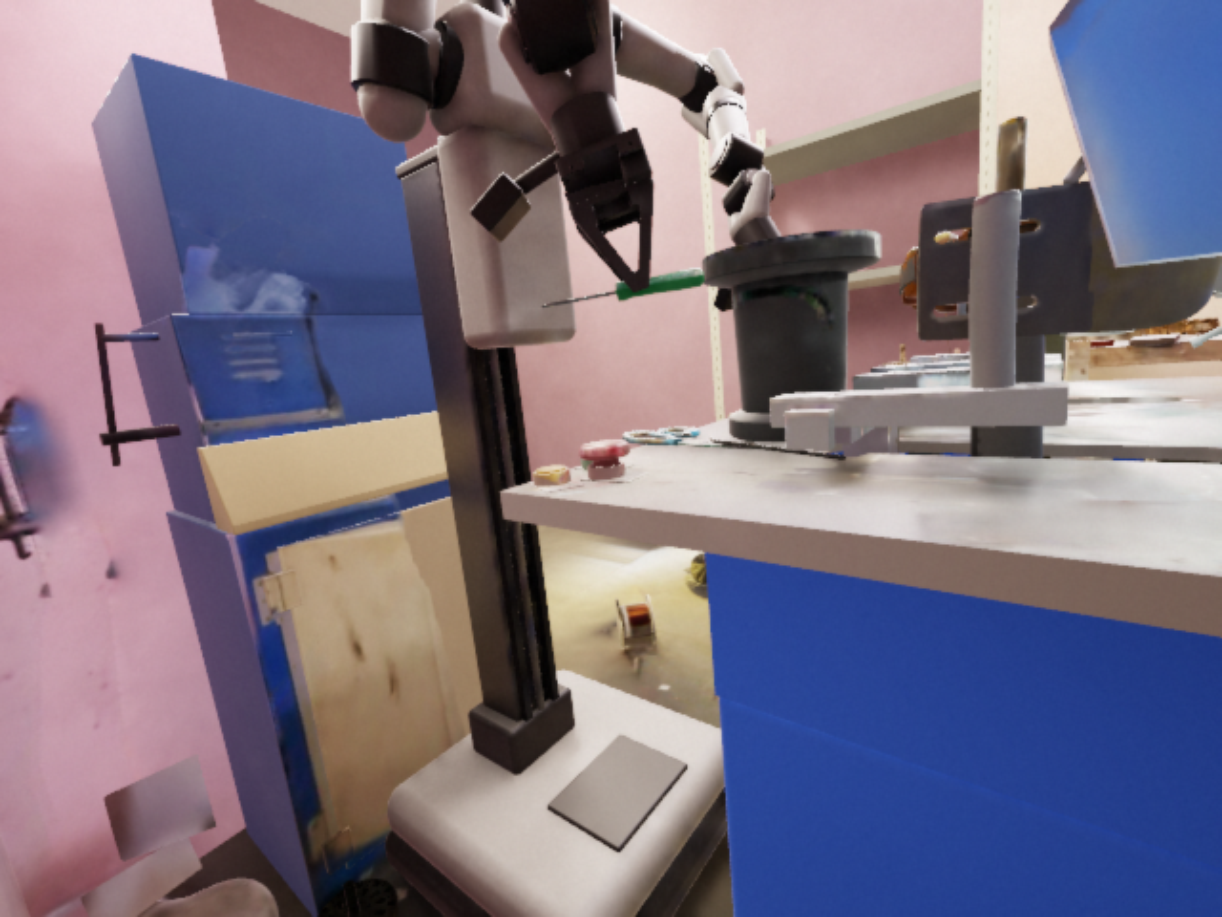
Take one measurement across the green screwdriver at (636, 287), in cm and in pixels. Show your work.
True size ≈ 13.6 cm
Opposite edges: (542, 306), (704, 275)
Apparent size = sqrt((704 - 542)^2 + (306 - 275)^2) = 165 px
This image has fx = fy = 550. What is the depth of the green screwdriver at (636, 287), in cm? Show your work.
Depth = focal length * true size / apparent size = 550 * 13.6 / 165 = 45.3 cm
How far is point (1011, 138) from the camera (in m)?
0.36
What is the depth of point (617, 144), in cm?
39.5
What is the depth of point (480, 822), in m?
0.88
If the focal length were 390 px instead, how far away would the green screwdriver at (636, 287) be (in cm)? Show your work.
Depth = focal length * true size / apparent size = 390 * 13.6 / 165 = 32.1 cm
